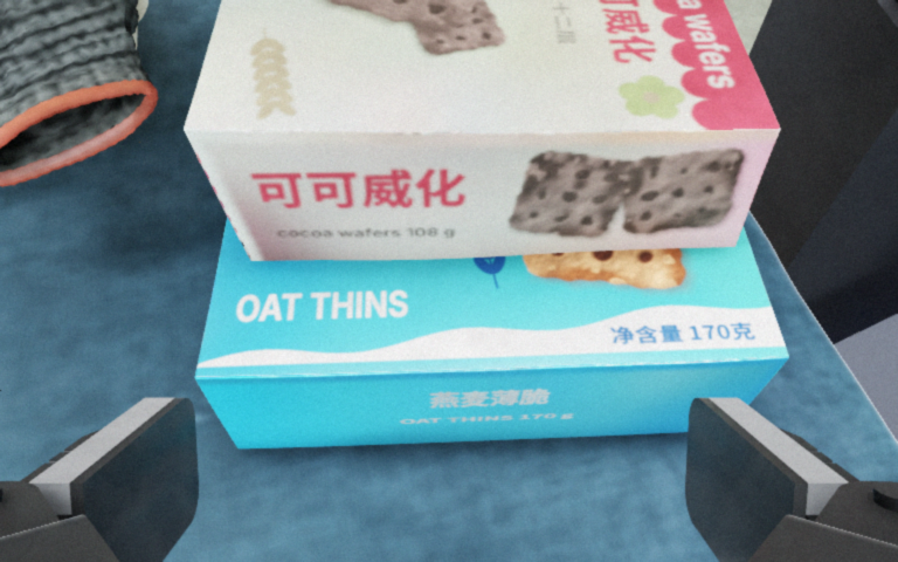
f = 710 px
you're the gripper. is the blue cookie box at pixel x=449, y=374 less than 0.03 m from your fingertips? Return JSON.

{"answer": false}

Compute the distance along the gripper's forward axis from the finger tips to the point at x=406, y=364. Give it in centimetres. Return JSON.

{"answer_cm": 6.2}

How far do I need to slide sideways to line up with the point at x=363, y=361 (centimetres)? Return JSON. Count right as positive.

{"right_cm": -2.2}

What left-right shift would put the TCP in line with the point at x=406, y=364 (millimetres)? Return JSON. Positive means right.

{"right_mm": -10}

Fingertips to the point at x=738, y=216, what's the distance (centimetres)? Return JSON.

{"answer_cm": 12.2}

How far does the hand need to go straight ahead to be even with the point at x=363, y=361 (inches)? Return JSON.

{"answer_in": 2.5}

